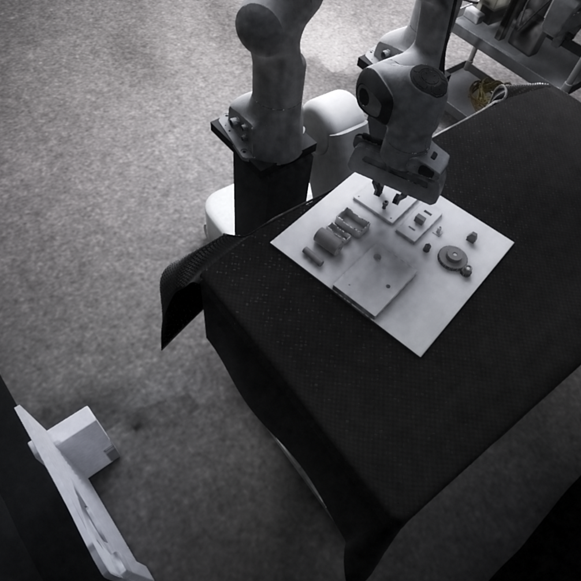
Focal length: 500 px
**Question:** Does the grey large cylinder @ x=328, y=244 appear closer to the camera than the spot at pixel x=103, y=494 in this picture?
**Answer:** Yes

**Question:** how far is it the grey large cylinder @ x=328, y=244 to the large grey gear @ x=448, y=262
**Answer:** ~0.26 m

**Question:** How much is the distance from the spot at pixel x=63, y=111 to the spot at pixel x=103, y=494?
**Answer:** ~1.78 m

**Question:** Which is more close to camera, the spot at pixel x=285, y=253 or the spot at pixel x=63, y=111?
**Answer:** The spot at pixel x=285, y=253

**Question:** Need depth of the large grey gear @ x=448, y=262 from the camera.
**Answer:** ~1.06 m

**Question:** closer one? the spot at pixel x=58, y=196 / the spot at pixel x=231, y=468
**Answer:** The spot at pixel x=231, y=468

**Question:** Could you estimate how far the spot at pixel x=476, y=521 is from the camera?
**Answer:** ~1.55 m

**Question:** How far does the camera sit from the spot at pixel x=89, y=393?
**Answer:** ~1.66 m

